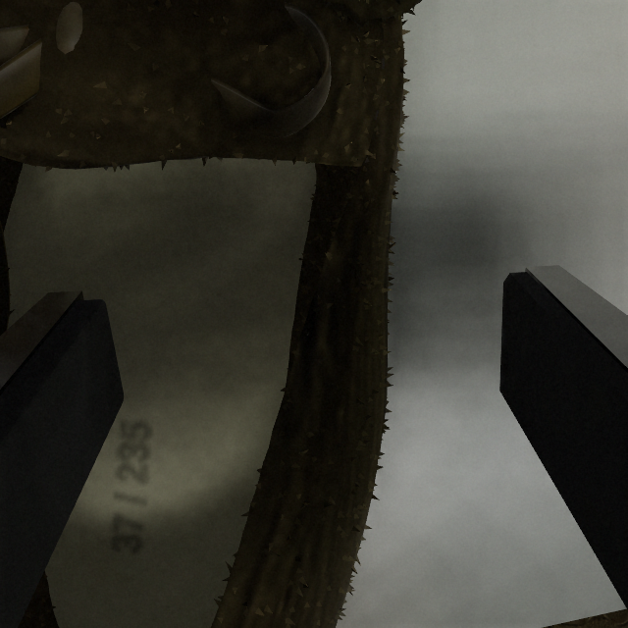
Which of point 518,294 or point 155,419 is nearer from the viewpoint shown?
point 518,294

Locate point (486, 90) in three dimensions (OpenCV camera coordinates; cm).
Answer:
(4.3, -5.6, 15.7)

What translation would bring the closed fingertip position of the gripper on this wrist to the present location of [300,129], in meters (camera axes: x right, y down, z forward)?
(-0.001, -0.031, 0.016)

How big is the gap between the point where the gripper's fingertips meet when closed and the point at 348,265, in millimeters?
24

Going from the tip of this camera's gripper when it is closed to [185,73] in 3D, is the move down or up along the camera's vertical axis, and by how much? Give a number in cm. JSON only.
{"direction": "up", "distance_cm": 3.6}

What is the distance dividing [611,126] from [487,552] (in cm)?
11.3

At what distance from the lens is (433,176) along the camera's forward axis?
0.159 metres

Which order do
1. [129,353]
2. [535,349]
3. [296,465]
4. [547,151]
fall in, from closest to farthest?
[535,349] < [296,465] < [129,353] < [547,151]

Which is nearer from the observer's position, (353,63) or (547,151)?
(353,63)

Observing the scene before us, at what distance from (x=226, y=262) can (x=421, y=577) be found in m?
0.097

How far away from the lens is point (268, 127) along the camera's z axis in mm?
90

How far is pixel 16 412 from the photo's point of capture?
51 millimetres

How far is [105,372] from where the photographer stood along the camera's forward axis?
73 mm

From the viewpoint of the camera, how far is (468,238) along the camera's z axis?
0.522 feet

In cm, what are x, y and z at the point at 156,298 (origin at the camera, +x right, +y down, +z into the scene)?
(-3.4, -0.3, 13.5)

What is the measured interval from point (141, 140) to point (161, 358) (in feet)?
0.196

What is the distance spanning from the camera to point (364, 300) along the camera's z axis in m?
0.101

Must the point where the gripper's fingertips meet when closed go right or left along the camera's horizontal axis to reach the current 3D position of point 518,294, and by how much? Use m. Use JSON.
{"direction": "right", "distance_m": 0.024}

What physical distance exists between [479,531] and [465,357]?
0.045 m

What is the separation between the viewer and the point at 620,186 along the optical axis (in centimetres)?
15.5

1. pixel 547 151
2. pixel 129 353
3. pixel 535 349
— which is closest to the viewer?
pixel 535 349

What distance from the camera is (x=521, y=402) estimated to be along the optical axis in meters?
0.071

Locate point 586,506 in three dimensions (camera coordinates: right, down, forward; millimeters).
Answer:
(24, 17, 56)

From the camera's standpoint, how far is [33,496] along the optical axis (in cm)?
5.3

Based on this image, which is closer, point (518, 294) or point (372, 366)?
point (518, 294)
